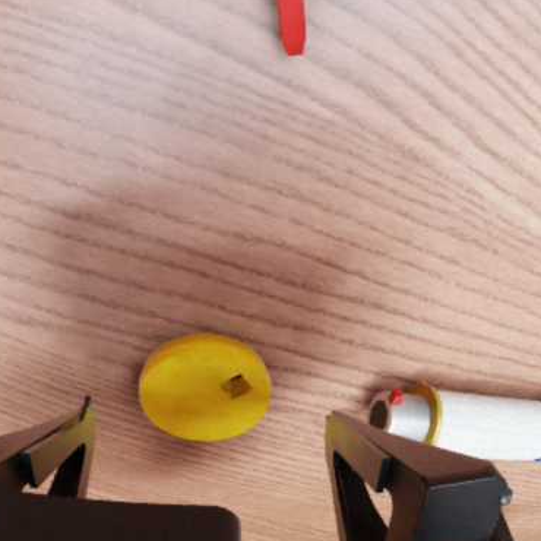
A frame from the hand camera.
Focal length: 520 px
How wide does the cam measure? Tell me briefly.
Roughly 50mm.
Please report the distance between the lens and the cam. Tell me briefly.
Estimated at 198mm.
